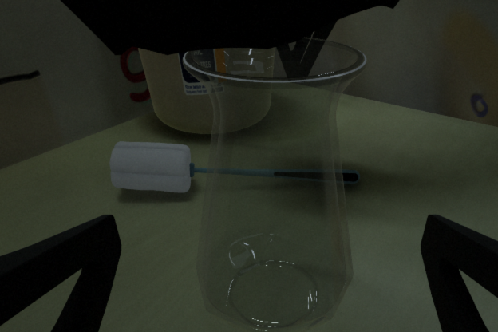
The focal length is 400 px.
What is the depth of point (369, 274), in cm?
31.5
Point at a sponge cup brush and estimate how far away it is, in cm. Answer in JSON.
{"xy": [149, 168], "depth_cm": 38.2}
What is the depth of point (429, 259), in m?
0.124
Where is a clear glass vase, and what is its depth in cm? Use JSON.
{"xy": [266, 291], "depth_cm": 22.0}
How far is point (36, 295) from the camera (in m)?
0.087
